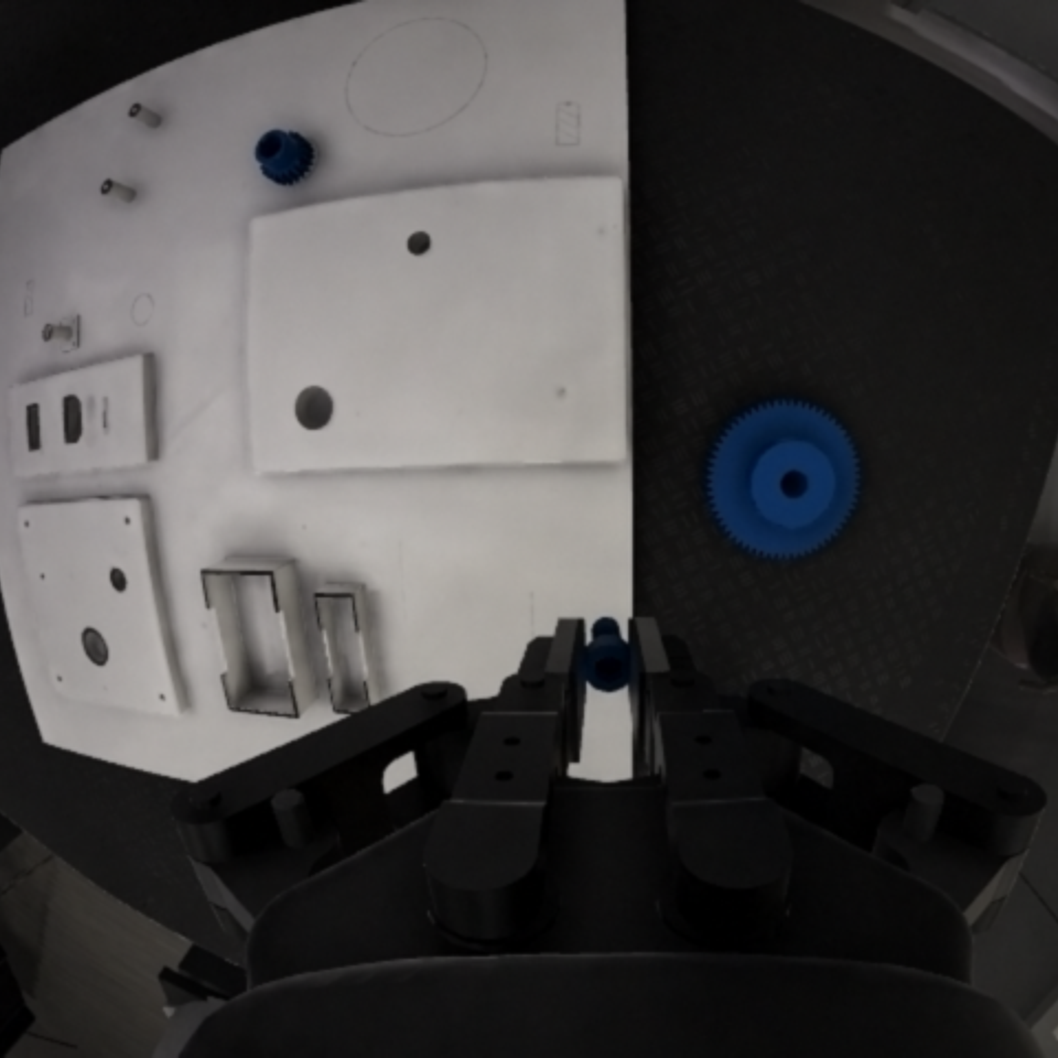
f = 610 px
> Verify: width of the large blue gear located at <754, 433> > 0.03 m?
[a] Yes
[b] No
a
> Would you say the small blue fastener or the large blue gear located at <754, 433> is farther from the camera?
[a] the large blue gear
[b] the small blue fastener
a
